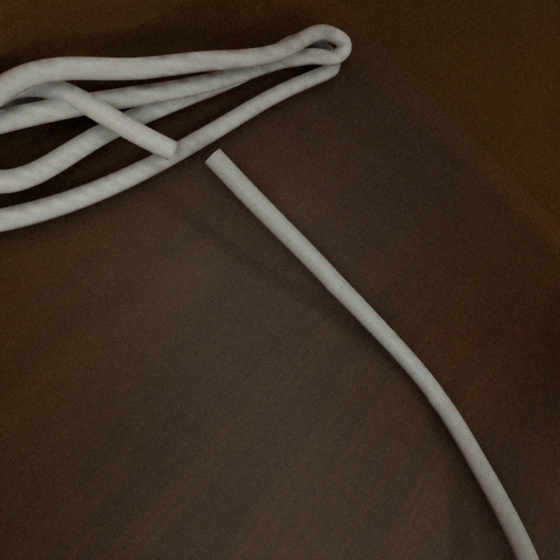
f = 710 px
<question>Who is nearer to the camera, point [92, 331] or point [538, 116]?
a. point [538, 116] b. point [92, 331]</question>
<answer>b. point [92, 331]</answer>
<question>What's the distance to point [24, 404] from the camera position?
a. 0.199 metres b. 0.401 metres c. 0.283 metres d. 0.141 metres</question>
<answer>a. 0.199 metres</answer>
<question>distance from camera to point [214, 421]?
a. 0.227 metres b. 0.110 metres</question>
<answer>a. 0.227 metres</answer>
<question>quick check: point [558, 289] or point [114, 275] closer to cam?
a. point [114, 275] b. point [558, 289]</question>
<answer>a. point [114, 275]</answer>
